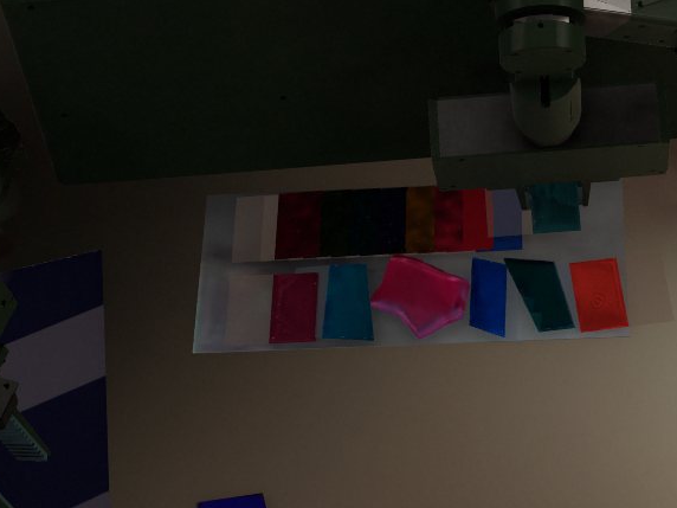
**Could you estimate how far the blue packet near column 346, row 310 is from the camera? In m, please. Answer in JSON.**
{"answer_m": 1.64}

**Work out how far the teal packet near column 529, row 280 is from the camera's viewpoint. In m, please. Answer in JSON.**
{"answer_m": 1.63}

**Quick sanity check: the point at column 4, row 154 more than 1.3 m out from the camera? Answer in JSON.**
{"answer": true}

